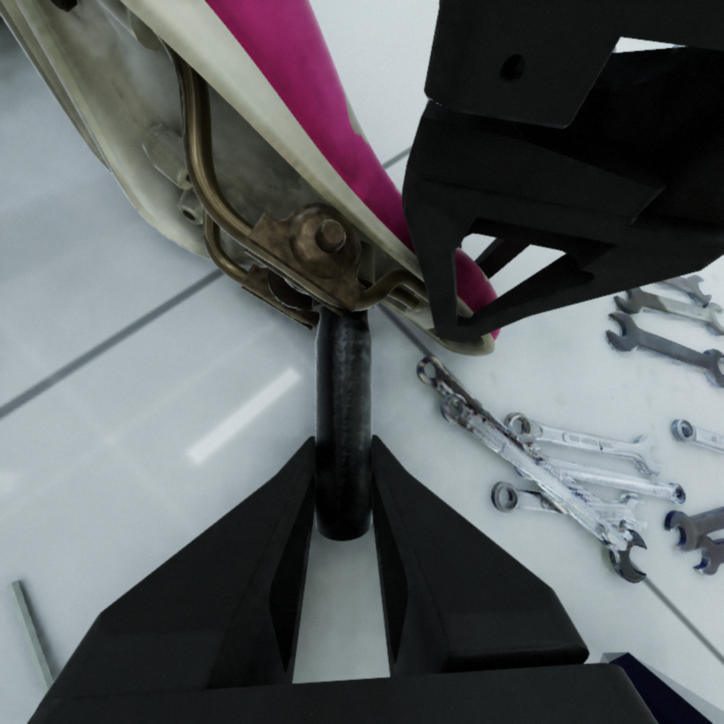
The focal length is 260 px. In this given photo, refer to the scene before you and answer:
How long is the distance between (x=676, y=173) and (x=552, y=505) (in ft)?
0.52

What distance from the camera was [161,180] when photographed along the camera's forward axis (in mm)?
114

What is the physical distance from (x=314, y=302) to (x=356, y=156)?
0.05 meters

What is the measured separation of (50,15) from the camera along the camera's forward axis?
0.08 metres

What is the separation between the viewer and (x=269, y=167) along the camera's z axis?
0.318 feet

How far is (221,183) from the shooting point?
111 mm

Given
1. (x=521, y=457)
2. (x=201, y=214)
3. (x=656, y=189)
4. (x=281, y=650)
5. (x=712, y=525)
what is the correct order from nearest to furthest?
(x=656, y=189)
(x=281, y=650)
(x=201, y=214)
(x=521, y=457)
(x=712, y=525)

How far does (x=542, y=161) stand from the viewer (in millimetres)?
46

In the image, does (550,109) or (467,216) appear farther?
(467,216)

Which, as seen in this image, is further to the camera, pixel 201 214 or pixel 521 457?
pixel 521 457

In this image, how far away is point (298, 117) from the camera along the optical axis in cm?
5.7

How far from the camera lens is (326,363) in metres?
0.10

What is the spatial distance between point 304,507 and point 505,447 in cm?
10.5

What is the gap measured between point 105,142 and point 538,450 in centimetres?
24.8

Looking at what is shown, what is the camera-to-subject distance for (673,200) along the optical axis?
1.93 inches

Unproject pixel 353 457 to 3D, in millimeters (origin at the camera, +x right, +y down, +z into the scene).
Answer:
(-3, 34, 94)

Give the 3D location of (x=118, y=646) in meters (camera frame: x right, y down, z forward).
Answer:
(-0.030, 0.035, 0.032)
